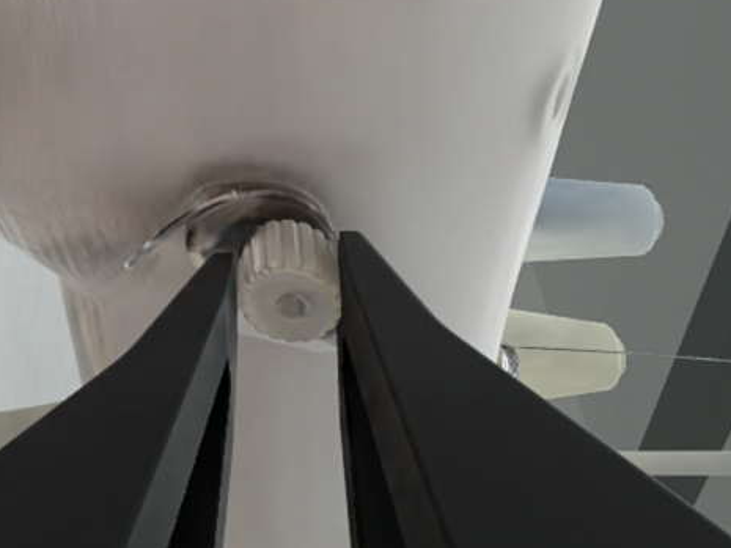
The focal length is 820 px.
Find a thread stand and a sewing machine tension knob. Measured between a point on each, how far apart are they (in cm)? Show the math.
Thread stand: pixel (695, 465), depth ≈ 66.0 cm
Sewing machine tension knob: pixel (283, 294), depth ≈ 10.5 cm
Gap in the image plane ≈ 38.7 cm
Depth gap = 66.0 - 10.5 = 55.5 cm
Total distance = √(gap in the image plane² + depth gap²) = √(38.7² + 55.5²) = 67.7 cm
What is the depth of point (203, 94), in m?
0.113
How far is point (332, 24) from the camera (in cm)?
10.6
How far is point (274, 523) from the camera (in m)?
0.167
